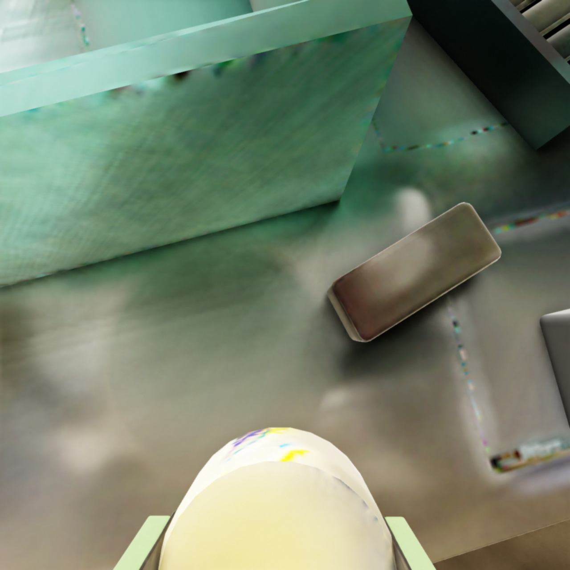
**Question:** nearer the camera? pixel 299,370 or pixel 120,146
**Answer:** pixel 120,146

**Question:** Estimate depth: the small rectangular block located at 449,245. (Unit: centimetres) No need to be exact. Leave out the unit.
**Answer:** 17

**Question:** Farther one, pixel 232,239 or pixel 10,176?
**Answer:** pixel 232,239

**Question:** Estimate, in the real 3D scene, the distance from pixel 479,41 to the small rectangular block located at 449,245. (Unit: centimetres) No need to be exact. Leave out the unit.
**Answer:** 12

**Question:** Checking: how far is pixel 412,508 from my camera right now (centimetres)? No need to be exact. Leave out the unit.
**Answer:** 18

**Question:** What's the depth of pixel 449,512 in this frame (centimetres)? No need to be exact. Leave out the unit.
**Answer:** 18

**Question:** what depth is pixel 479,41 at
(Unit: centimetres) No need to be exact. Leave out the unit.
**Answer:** 19

